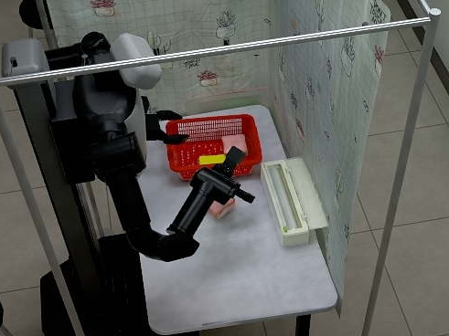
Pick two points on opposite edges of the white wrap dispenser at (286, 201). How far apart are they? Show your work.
Real size ≈ 17.7 cm
Opposite edges: (269, 207), (318, 192)
Size in pixels = √((318 - 269)² + (207 - 192)²) = 51 px
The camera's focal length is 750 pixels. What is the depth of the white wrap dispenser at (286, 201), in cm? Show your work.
Distance from the camera = focal length × real size / size in pixels = 750 × 17.7 / 51 = 260.3 cm
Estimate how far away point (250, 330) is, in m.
3.224
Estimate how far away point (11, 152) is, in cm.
155.9
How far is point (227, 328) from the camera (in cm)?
323.2
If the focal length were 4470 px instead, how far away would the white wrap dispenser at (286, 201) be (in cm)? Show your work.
Distance from the camera = focal length × real size / size in pixels = 4470 × 17.7 / 51 = 1551.4 cm
